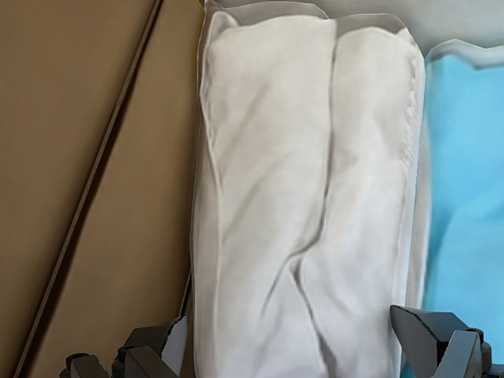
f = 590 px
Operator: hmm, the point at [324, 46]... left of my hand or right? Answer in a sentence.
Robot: Relative to the gripper, the point at [324, 46] is on the right.
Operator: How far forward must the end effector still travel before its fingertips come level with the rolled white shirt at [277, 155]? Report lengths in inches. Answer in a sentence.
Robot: For the fingertips to be even with the rolled white shirt at [277, 155], the arm must advance 1.5 inches.
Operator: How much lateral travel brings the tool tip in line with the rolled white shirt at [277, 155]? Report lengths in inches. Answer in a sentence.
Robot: To be in line with the rolled white shirt at [277, 155], the fingertips should slide 0.1 inches to the left.
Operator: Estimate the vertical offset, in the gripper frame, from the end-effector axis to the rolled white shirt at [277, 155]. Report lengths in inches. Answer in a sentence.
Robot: In gripper coordinates, the vertical delta from the gripper's pointing axis to the rolled white shirt at [277, 155] is 2.4 inches up.
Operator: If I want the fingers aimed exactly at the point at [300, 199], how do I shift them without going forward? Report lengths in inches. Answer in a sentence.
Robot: For a straight-on approach to the point at [300, 199], shift the end effector 0.3 inches to the right and 1.7 inches up.
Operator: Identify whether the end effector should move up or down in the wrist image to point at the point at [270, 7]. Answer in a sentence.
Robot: In the camera picture, the vertical way to aim at the point at [270, 7] is up.
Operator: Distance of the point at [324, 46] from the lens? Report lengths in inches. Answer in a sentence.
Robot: Looking through the camera, the point at [324, 46] is about 10.9 inches away.
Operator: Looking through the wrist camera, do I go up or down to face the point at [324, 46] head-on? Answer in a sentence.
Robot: As shown by the wrist cam, the gripper reaches the point at [324, 46] in aim by moving up.
